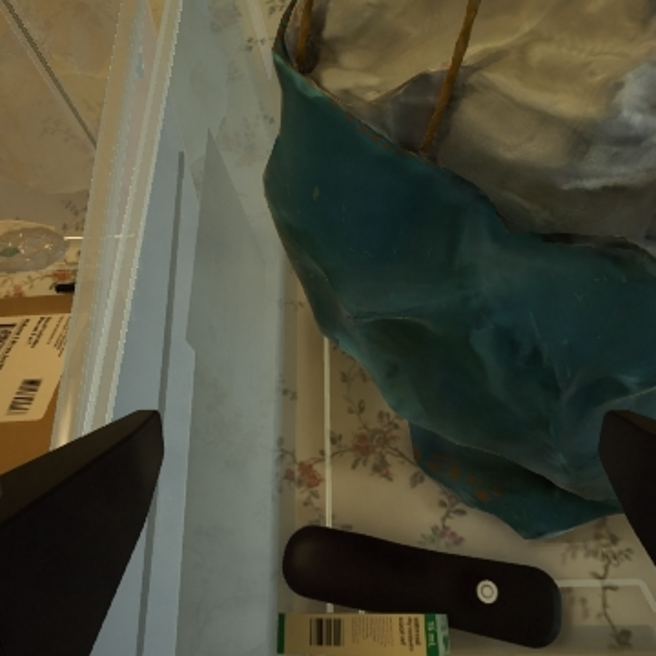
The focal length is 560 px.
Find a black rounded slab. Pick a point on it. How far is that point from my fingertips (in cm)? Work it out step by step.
Where the fingertips would meet: at (379, 435), depth ≈ 11.2 cm
Black rounded slab: at (317, 551), depth ≈ 40.1 cm
Forward = object depth − fingertip depth = 40.1 − 11.2 = 28.9 cm
Right of the fingertips ≈ -1.2 cm
Down from the fingertips ≈ 13.7 cm
Straight-line distance = √(forward² + right² + down²) = √(28.9² + (-1.2)² + 13.7²) = 32.0 cm
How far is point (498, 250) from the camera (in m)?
0.22
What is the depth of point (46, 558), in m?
0.07
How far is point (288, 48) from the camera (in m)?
0.23
